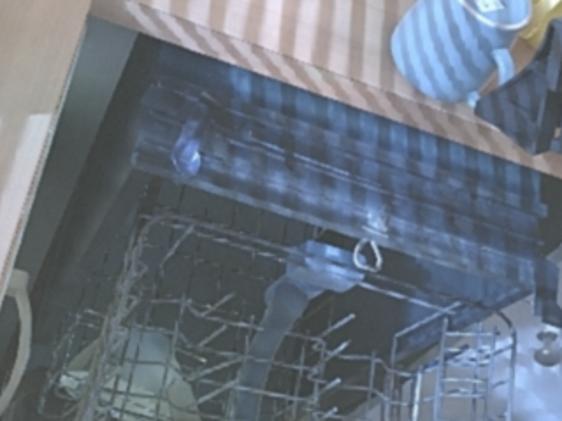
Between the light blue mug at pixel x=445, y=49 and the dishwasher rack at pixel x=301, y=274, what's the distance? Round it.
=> 0.28 m.
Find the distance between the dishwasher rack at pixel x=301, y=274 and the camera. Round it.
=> 0.96 m.
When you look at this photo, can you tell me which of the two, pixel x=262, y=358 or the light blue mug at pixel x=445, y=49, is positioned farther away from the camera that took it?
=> Pixel x=262, y=358.
